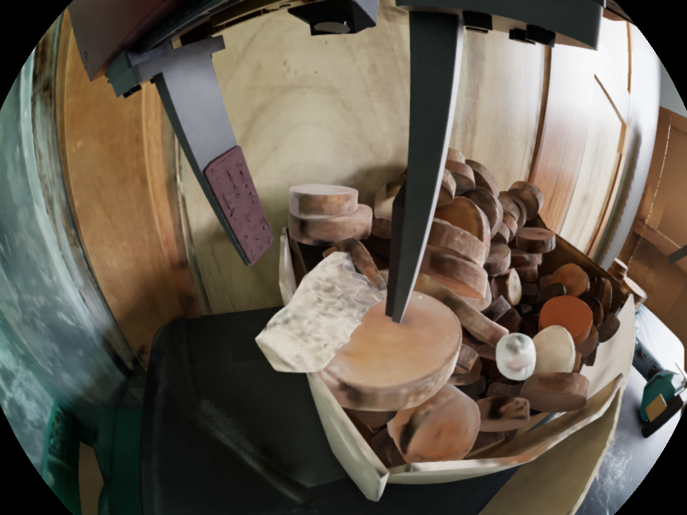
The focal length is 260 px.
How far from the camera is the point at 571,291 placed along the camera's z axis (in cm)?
22.1

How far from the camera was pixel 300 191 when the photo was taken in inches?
8.17

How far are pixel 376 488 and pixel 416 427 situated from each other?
0.034m

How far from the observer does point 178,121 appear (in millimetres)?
64

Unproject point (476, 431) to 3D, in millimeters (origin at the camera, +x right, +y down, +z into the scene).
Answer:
(70, 92, 101)

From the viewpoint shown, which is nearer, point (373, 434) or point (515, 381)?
point (373, 434)

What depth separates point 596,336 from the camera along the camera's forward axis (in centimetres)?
16.6

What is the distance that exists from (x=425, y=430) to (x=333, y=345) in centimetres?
6.1

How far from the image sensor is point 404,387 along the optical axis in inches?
3.69

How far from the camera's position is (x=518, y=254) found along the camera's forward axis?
11.01 inches

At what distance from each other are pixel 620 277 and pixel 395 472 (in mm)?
764

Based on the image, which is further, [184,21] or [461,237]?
[461,237]

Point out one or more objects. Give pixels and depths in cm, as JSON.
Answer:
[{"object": "loose wooden disc", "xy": [317, 237], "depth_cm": 20.4}]

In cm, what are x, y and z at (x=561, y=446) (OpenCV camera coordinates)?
(15.7, 13.6, 10.0)

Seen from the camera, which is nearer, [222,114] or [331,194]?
[222,114]

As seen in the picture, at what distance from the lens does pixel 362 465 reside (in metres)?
0.084

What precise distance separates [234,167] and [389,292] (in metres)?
0.075

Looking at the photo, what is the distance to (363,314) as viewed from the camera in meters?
0.134
